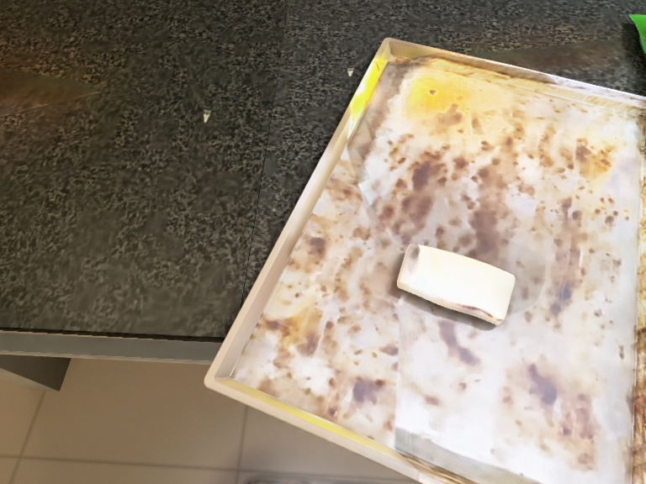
### Tell me whether the spot at pixel (346, 29) is closer to the camera than the rolled dough pastry at (480, 281). Write 1 for yes and 0 for no.
0

### Give me the depth of the spot at pixel (621, 34).
773mm

### Compute the depth of the spot at pixel (564, 423) in camera coordinates.
447mm

### At what distance from the camera does the spot at pixel (383, 351) appear?
488mm

### Tell me the distance from the viewpoint to the spot at pixel (203, 224).
582mm

### Give me the depth of the spot at pixel (149, 283).
539mm

### If I'm looking through this camera, how far away is the spot at pixel (304, 299)?
521mm

### How far would I have to move to get from the rolled dough pastry at (480, 281) to the spot at pixel (203, 224) in a straight line?
357mm

